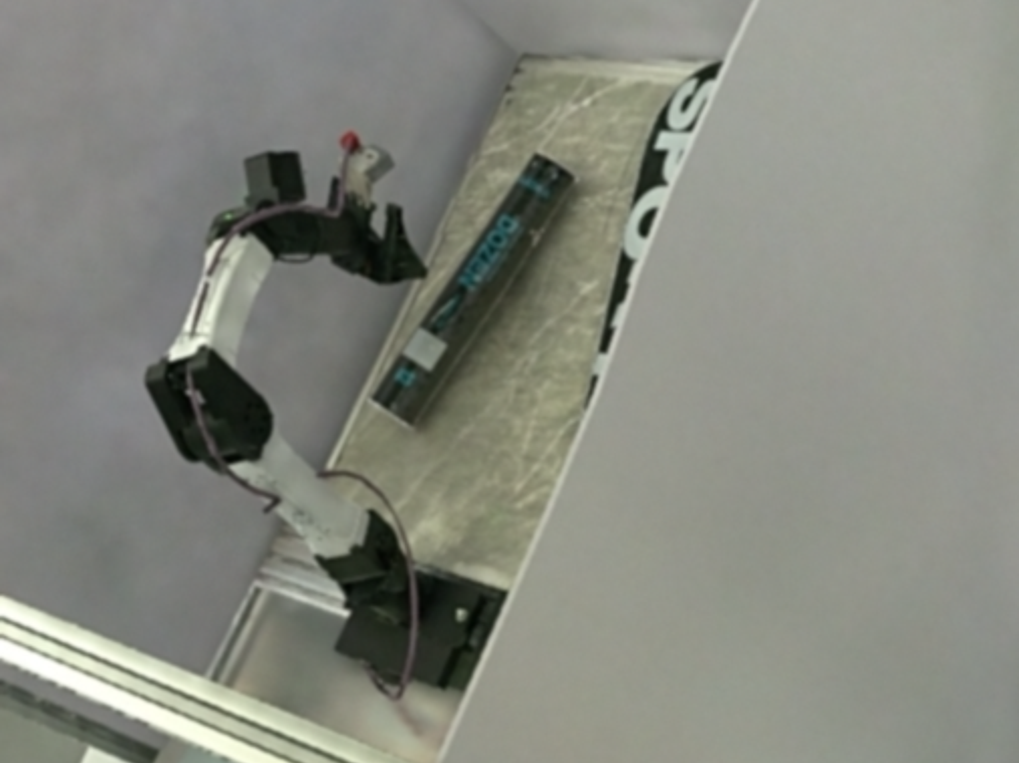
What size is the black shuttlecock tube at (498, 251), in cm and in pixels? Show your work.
Physical size ≈ 39.0 cm
Opposite edges: (389, 414), (559, 163)
Size in pixels = √((559 − 389)² + (414 − 163)²) = 303 px
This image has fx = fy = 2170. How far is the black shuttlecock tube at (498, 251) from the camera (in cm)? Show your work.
Distance = focal length × physical size / size in pixels = 2170 × 39.0 / 303 = 279.3 cm
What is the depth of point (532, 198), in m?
2.825
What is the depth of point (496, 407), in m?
2.754
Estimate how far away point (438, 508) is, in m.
2.720
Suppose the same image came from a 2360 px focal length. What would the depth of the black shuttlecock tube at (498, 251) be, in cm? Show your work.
Distance = focal length × physical size / size in pixels = 2360 × 39.0 / 303 = 303.8 cm
